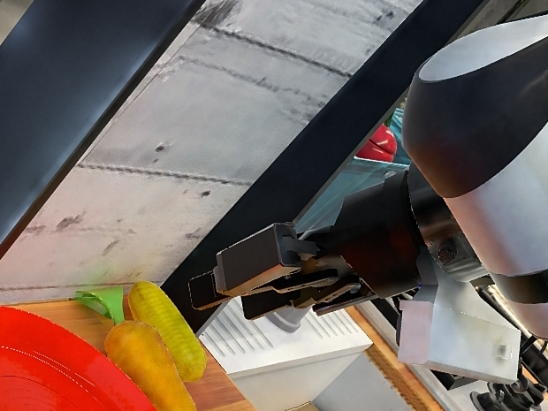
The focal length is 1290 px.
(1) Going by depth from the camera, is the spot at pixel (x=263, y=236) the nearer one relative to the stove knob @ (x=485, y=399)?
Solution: yes
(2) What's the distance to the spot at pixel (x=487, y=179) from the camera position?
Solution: 644 millimetres
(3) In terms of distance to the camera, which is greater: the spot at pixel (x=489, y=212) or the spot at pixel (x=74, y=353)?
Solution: the spot at pixel (x=74, y=353)
